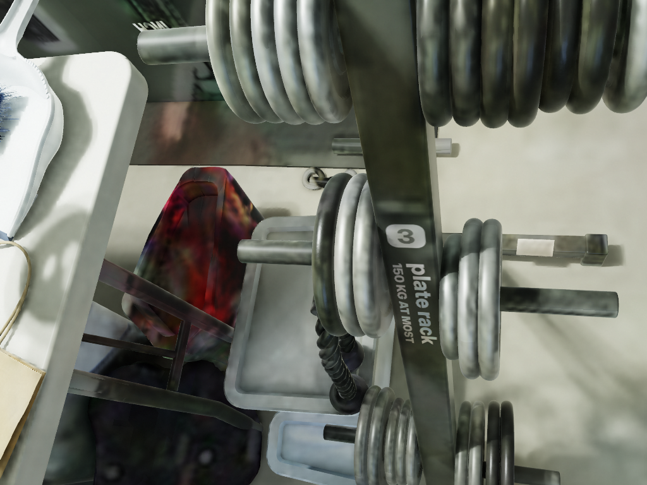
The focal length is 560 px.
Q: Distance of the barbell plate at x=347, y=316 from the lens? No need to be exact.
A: Maybe 20 inches.
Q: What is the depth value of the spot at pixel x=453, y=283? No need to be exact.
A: 21 inches from the camera.
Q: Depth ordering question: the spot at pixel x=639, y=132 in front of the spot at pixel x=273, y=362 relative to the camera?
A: nope
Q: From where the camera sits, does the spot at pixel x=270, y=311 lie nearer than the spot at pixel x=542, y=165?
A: yep
